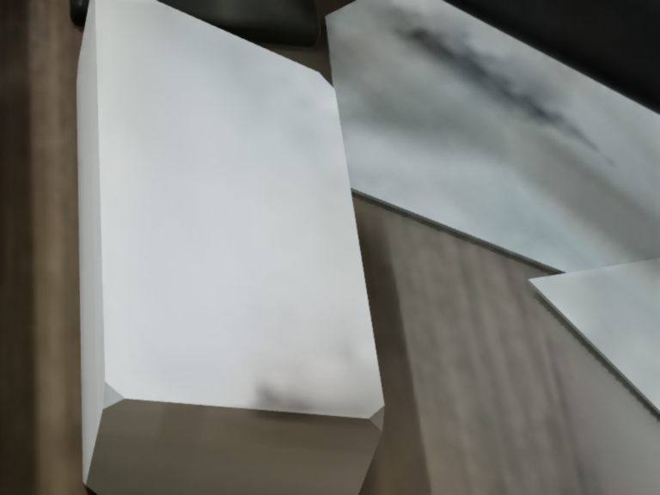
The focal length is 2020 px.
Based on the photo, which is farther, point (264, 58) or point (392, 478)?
point (264, 58)

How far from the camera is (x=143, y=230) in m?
0.450

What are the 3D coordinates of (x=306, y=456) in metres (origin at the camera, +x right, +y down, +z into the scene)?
(-0.005, 0.045, 0.434)

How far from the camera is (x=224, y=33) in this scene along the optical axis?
50.4cm

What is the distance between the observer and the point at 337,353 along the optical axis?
437mm

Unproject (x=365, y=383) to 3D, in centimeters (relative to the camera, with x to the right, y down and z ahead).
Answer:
(0.8, 2.9, 43.3)

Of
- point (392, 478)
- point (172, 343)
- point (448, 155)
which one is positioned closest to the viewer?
point (172, 343)

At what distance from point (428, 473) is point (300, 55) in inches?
5.70

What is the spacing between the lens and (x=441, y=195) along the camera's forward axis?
0.529m

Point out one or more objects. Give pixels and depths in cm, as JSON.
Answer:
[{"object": "white flat box", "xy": [279, 346], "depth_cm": 43.5}]

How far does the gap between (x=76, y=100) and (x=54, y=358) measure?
8.8cm

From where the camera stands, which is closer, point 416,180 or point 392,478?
point 392,478

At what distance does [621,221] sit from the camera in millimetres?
537

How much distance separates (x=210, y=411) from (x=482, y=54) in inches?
7.49

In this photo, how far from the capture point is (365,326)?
1.459 feet

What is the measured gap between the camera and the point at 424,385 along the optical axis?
1.586 feet

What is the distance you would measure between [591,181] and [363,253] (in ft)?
0.244

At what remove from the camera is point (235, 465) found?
434mm
